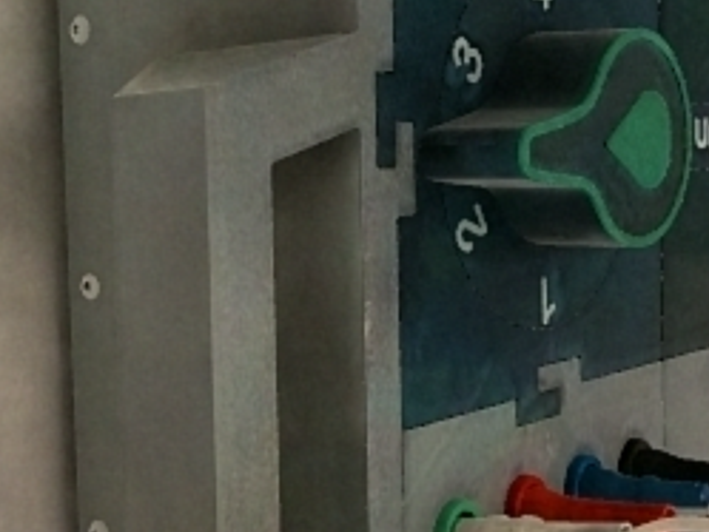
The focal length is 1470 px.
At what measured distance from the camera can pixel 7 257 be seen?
28.8cm

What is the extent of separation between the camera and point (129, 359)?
0.755 feet

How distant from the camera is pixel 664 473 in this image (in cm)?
31.6

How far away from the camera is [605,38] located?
0.897 ft

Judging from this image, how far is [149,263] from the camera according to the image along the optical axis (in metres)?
0.226

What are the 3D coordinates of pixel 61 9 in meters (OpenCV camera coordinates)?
(-0.058, -0.051, 0.289)

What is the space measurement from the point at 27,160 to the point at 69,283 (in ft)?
0.085

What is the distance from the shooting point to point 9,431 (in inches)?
11.40

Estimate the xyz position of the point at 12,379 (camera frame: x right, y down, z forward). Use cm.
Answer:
(-6.8, 2.3, 29.0)

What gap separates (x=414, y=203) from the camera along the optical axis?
25.8cm

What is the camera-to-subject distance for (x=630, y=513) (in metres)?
0.272

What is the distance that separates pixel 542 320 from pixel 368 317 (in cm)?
5.7

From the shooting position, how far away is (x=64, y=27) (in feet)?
0.946

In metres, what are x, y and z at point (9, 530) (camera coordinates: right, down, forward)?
(-0.068, 0.052, 0.290)
